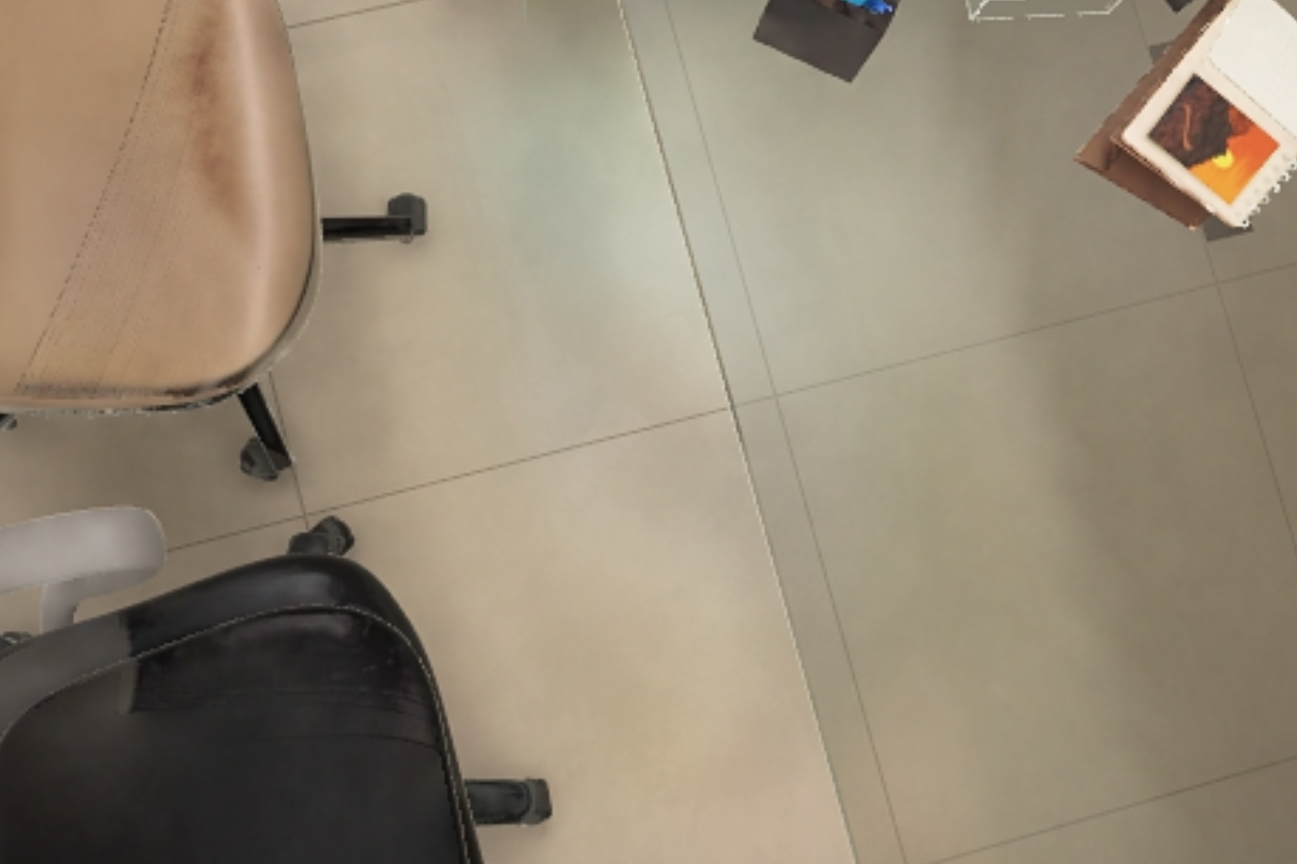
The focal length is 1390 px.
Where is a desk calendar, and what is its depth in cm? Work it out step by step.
Location: (1179, 134)
Edges: (1155, 64), (1288, 178)
Size in the image = sqrt((1288 - 1155)^2 + (178 - 64)^2) = 175 px
Real size ≈ 12.6 cm
Distance = focal length * real size / size in the image = 1390 * 12.6 / 175 = 100.1 cm
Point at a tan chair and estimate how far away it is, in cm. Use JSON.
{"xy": [106, 72], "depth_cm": 118.3}
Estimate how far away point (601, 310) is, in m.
1.73
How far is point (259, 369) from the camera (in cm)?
122.8
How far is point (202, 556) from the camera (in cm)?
166.3
